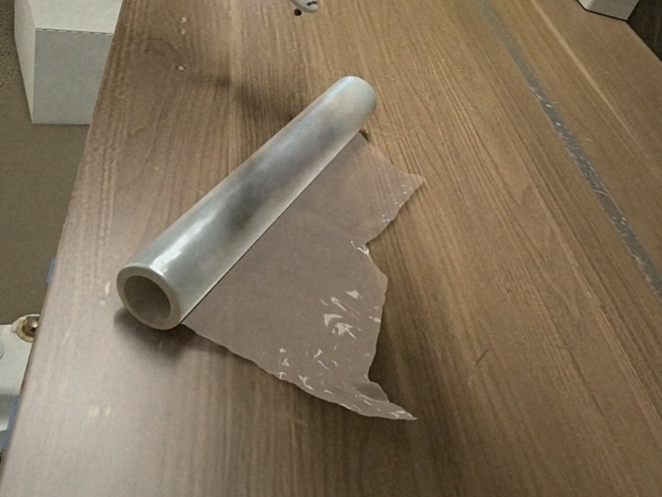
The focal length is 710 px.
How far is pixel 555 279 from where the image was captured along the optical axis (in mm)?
554

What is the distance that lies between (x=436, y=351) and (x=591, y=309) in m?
0.155

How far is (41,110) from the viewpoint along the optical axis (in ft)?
5.996

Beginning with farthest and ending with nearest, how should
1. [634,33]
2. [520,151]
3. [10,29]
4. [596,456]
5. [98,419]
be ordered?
1. [10,29]
2. [634,33]
3. [520,151]
4. [596,456]
5. [98,419]

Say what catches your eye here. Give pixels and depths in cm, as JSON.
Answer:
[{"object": "clear plastic wrap", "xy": [277, 309], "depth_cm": 43.8}]

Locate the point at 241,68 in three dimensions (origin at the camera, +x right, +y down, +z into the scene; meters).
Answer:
(-0.083, -0.166, 0.647)

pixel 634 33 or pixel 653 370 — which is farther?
pixel 634 33

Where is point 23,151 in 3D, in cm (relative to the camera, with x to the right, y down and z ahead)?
(-77.7, -24.5, 175.7)

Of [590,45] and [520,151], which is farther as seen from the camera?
[590,45]

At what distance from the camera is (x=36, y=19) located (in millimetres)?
1690

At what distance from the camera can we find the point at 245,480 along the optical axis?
1.154ft

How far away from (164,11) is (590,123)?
1.544ft

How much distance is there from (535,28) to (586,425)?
0.667 meters

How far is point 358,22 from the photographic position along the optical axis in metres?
0.803

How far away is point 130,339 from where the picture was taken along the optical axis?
0.391 meters

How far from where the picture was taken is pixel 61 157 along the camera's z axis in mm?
1782

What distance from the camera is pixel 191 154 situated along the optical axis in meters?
0.530

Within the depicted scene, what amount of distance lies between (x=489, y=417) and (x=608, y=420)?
0.088 metres
